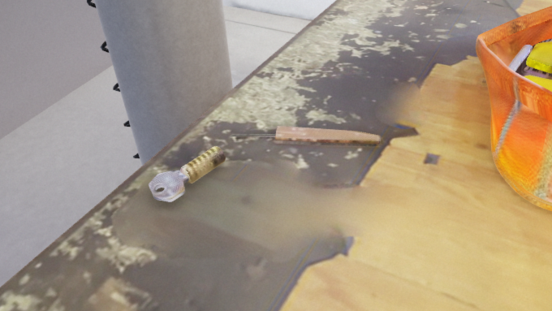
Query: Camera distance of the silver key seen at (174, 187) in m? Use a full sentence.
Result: Measured from the camera, the silver key seen at (174, 187) is 0.295 m away.
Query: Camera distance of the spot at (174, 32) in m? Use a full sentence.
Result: Measured from the camera, the spot at (174, 32) is 0.642 m away.
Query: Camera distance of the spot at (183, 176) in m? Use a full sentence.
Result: Measured from the camera, the spot at (183, 176) is 0.302 m away.
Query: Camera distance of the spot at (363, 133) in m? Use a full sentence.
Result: Measured from the camera, the spot at (363, 133) is 0.334 m away.
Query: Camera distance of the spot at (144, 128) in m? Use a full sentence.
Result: Measured from the camera, the spot at (144, 128) is 0.751 m away.
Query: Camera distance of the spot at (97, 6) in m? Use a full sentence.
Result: Measured from the camera, the spot at (97, 6) is 0.656 m away.
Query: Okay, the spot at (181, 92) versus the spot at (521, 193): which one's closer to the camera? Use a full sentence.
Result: Of the spot at (181, 92) and the spot at (521, 193), the camera is closer to the spot at (521, 193).
